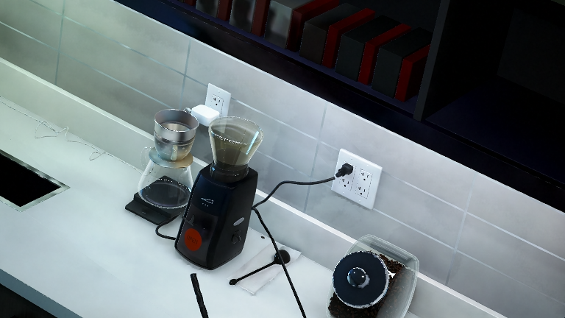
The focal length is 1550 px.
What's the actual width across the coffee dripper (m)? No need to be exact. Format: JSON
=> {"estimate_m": 0.1}
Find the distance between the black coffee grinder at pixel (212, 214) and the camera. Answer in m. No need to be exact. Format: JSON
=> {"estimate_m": 3.6}
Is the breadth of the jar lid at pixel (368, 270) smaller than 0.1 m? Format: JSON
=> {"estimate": false}
